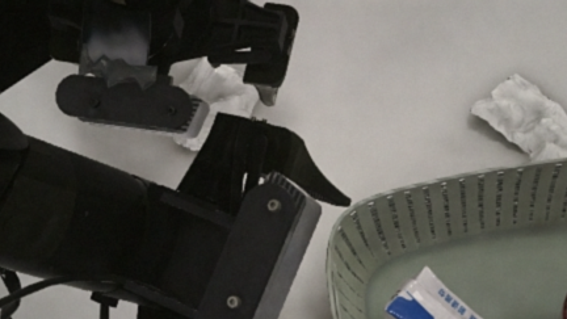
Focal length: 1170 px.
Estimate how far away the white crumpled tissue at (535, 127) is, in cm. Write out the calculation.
Physical span: about 3.8 cm
Edge pixels: (521, 146), (556, 102)
Span in pixels = sqrt((556 - 521)^2 + (146 - 102)^2) = 56 px
Depth = focal length * physical span / span in pixels = 1170 * 3.8 / 56 = 79.4 cm
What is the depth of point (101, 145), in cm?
83.9
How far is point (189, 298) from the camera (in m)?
0.500
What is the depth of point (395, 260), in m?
0.782
